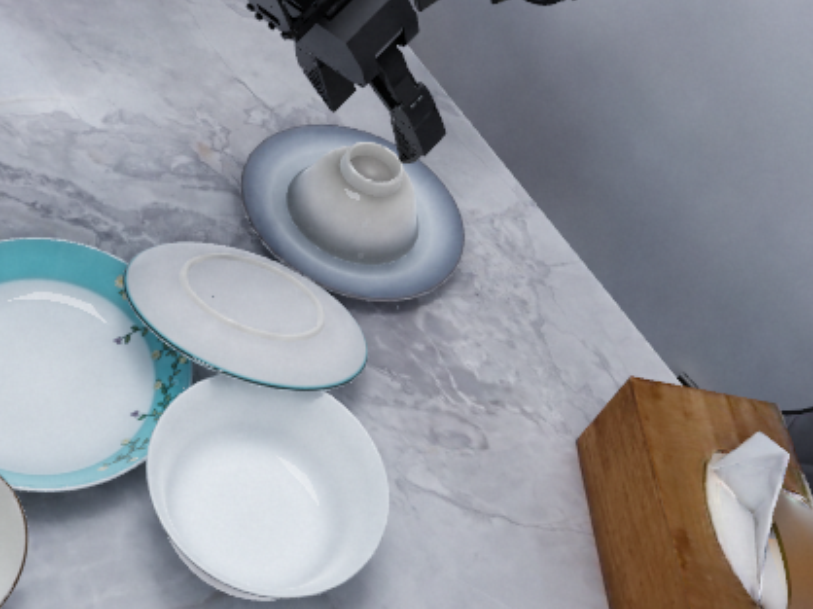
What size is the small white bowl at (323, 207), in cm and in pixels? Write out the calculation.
Real size ≈ 10.5 cm
Edge pixels: (324, 154), (386, 262)
Size in the image = √((386 - 324)² + (262 - 154)²) = 125 px
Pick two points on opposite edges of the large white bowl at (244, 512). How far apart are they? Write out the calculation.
Real size ≈ 15.7 cm
Edge pixels: (146, 471), (388, 512)
Size in the image = √((388 - 146)² + (512 - 471)²) = 245 px
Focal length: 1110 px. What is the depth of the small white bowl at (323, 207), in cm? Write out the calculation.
Depth = focal length · real size / size in the image = 1110 · 10.5 / 125 = 93.2 cm
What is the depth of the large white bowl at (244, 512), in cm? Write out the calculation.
Depth = focal length · real size / size in the image = 1110 · 15.7 / 245 = 71.1 cm
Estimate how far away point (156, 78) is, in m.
1.036
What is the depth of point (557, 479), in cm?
83.1
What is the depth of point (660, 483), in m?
0.740
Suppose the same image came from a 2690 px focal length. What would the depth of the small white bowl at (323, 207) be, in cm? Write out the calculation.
Depth = focal length · real size / size in the image = 2690 · 10.5 / 125 = 226.0 cm
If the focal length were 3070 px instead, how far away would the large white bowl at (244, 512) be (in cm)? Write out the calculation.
Depth = focal length · real size / size in the image = 3070 · 15.7 / 245 = 196.7 cm
